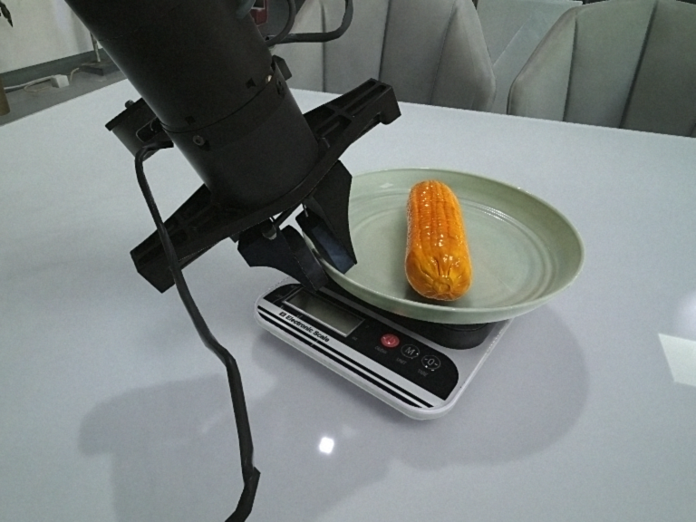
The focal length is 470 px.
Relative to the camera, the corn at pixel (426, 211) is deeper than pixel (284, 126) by 11 centimeters.
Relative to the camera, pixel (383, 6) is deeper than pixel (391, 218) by 66 centimeters.
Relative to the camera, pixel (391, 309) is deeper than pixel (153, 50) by 11 centimeters.
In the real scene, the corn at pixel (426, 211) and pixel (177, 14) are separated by 20 centimeters, point to point.
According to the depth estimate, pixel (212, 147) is 20 centimeters from the camera.
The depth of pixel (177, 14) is 16 centimeters.
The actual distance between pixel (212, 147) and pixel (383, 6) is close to 99 centimeters.
